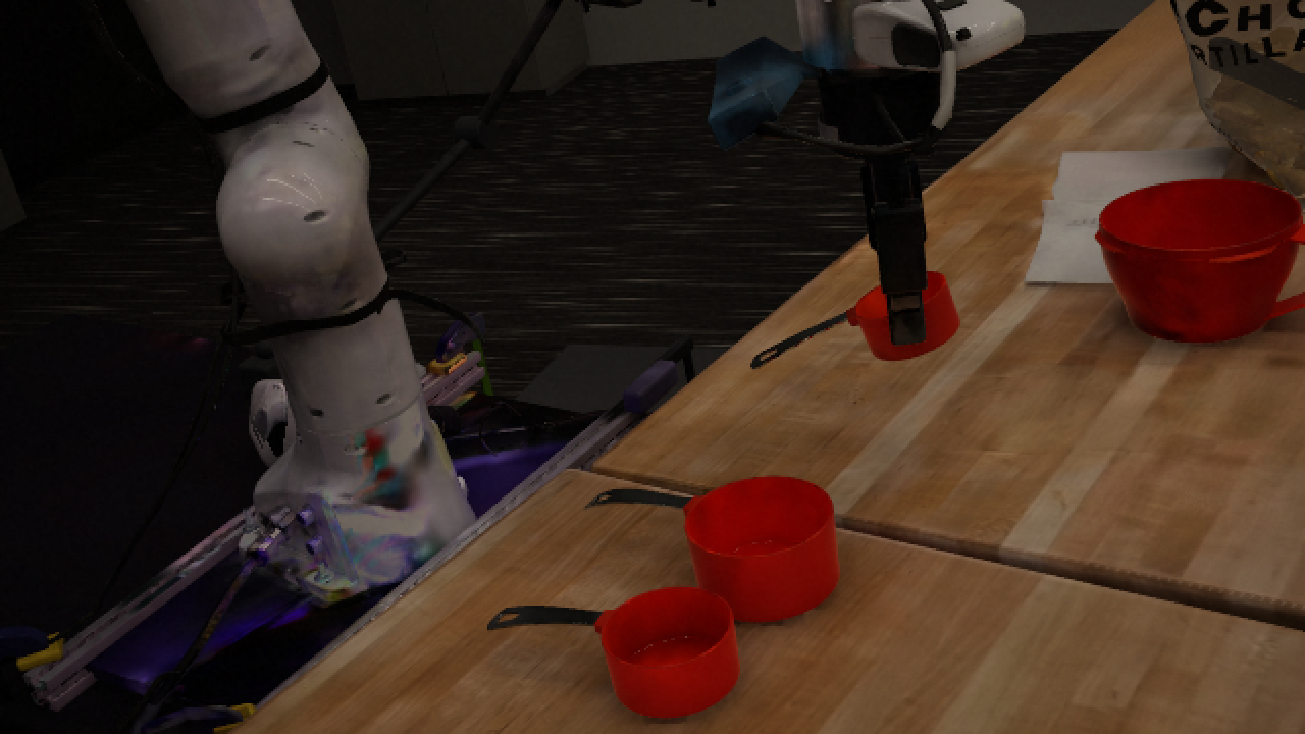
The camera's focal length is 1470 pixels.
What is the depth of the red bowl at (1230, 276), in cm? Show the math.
Real size ~ 12.6 cm
Edge pixels: (1105, 260), (1294, 260)
Size in the image = 1294 - 1105 = 189 px
Distance = focal length * real size / size in the image = 1470 * 12.6 / 189 = 98.0 cm
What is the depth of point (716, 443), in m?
1.046
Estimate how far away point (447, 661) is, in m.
0.864
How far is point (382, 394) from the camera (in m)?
1.207
